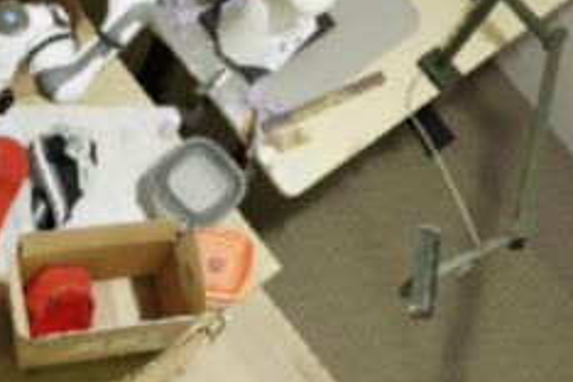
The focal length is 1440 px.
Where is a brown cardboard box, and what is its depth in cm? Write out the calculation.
Position in the image: (131, 295)
Endpoints: (7, 303), (203, 276)
Size in the image = sqrt((203 - 7)^2 + (303 - 276)^2) = 198 px
Physical size ≈ 36.7 cm
Distance = focal length * physical size / size in the image = 1440 * 36.7 / 198 = 266.9 cm
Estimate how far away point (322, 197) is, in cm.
403.3
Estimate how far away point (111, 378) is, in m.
2.895
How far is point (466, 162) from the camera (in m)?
4.134
